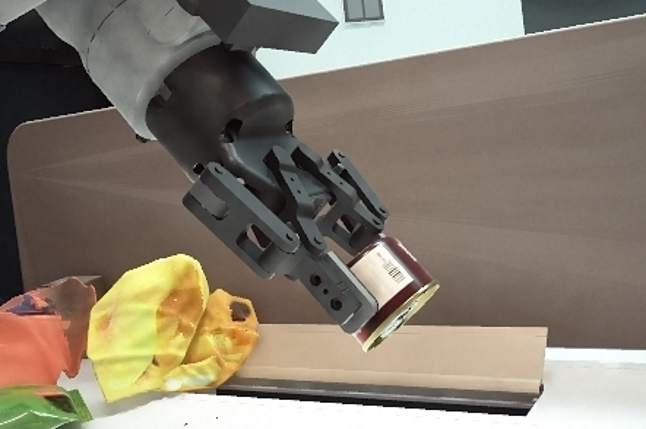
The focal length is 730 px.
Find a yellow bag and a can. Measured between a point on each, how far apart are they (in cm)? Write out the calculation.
Yellow bag: pixel (148, 305), depth ≈ 79.8 cm
Can: pixel (398, 299), depth ≈ 36.2 cm
Offset across the image ≈ 27.2 cm
Depth offset = 79.8 - 36.2 = 43.6 cm
Straight-line distance = √(offset across the image² + depth offset²) = √(27.2² + 43.6²) = 51.4 cm
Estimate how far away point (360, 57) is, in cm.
214.5
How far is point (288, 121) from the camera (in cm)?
44.6
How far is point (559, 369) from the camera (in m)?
0.731
